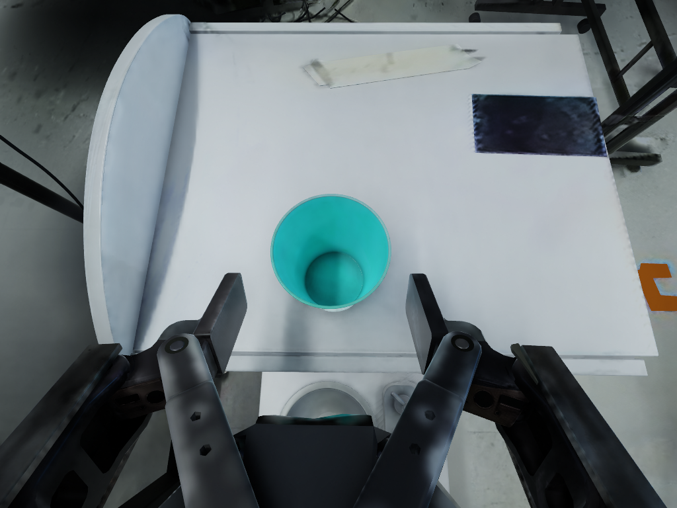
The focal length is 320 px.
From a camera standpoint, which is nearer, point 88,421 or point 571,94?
point 88,421

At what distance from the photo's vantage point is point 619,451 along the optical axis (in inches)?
2.76

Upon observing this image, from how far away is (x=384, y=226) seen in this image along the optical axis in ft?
0.428

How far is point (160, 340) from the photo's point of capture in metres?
0.107

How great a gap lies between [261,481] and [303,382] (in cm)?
49.2

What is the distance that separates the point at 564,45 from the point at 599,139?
8.3cm

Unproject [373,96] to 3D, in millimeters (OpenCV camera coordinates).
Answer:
(26, -114, 230)

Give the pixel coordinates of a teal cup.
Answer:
(326,263)

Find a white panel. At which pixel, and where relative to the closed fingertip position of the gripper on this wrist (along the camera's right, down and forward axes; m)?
[151,93], offset (-0.112, -0.112, 0.047)

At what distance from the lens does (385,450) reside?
0.226 feet

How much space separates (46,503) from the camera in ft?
0.229

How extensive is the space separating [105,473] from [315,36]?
0.928 ft

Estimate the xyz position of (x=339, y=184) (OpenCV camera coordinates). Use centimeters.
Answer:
(0.1, -4.6, 21.1)

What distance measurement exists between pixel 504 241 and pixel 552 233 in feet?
0.103

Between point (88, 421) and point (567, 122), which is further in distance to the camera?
point (567, 122)

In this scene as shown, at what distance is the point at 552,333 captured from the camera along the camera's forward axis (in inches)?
7.23

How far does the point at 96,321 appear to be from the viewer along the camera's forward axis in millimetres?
164

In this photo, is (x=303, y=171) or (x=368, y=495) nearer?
(x=368, y=495)

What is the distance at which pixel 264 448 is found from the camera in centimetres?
7.6
